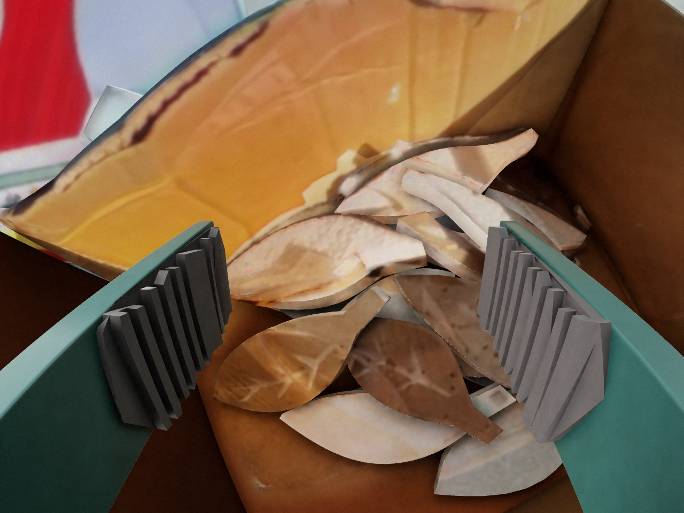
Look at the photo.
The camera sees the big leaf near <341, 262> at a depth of 171 mm.
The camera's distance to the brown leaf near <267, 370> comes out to 169 mm.
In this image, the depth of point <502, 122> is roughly 187 mm.
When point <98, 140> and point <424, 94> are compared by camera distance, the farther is point <424, 94>.
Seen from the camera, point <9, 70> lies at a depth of 68 mm.
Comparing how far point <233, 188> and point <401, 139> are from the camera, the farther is point <401, 139>.
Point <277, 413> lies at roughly 186 mm from the camera.
